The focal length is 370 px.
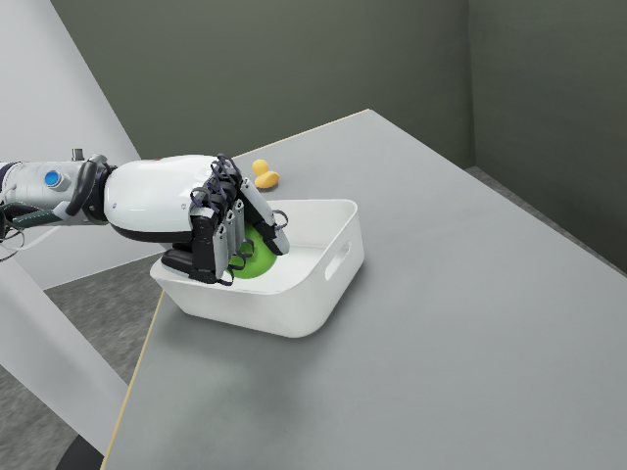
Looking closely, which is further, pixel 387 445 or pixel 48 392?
pixel 48 392

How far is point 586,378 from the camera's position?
33.2 cm

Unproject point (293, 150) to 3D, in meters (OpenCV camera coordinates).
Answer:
(-0.063, -0.265, 1.153)

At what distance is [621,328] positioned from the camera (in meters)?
0.361

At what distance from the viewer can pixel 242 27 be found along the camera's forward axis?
1.837 meters

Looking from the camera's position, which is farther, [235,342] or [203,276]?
[235,342]

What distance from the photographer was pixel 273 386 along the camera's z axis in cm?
42.8

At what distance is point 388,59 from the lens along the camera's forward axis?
77.62 inches

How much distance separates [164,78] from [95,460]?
170.1 cm

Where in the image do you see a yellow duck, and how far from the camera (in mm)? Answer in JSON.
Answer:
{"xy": [264, 176], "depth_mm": 928}

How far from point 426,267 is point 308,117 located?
1.730 m

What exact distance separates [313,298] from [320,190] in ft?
1.411

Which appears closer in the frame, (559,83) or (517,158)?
(559,83)

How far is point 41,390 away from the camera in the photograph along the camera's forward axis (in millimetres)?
862

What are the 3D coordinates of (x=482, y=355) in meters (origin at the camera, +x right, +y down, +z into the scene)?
(0.174, 0.125, 0.381)

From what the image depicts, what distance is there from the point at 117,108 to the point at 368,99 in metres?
1.364

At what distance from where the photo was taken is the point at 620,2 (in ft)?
3.380

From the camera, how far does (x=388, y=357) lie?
16.26 inches
